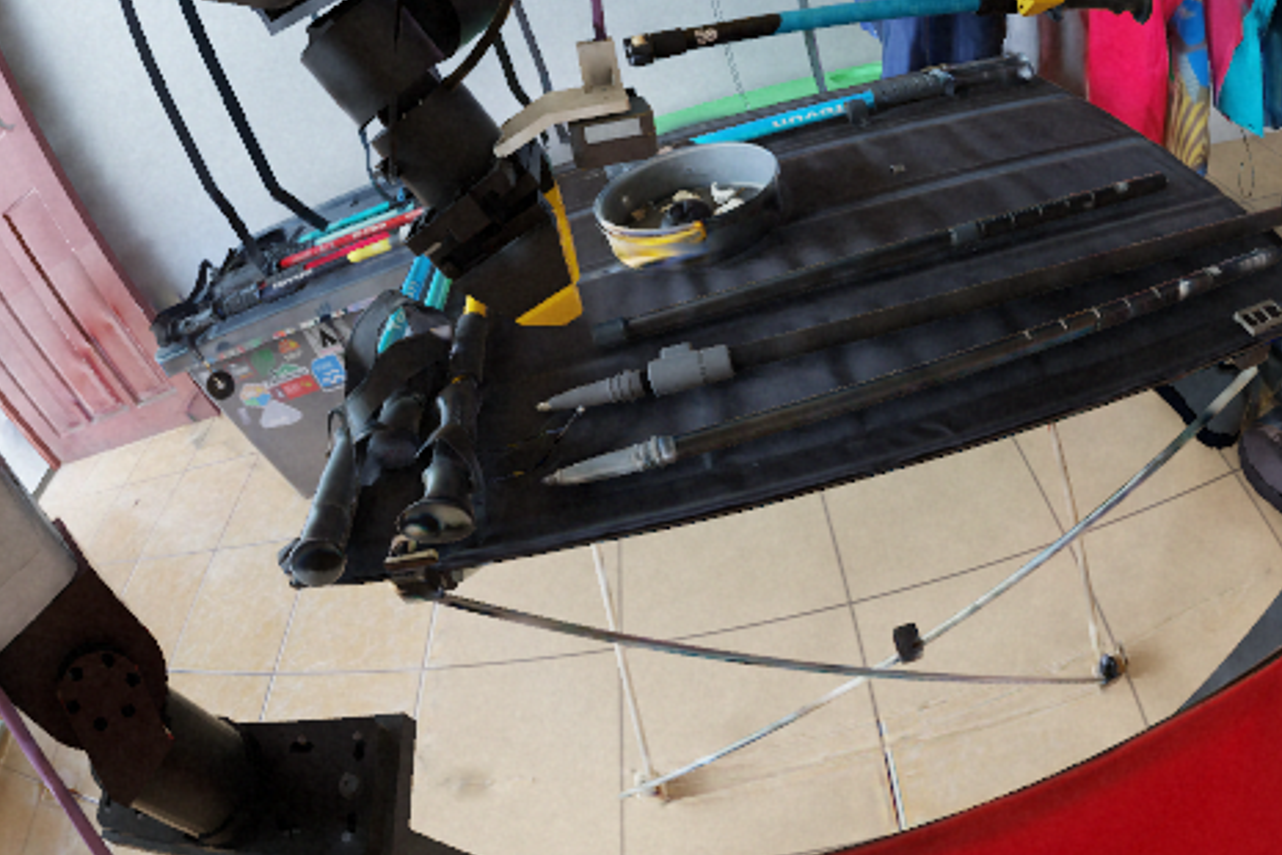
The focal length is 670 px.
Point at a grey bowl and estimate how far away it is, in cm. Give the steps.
Location: (740, 227)
Endpoints: (601, 230), (776, 186)
Size in pixels = √((776 - 601)² + (230 - 186)²) = 180 px
Physical size ≈ 14.1 cm
Depth = focal length · physical size / size in pixels = 670 · 14.1 / 180 = 52.5 cm
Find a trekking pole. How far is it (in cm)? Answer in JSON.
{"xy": [315, 561], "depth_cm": 34.2}
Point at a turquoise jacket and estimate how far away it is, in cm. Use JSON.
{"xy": [1236, 95], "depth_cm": 62.0}
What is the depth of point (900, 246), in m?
0.425
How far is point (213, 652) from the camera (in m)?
0.992
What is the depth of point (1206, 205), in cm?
37.3
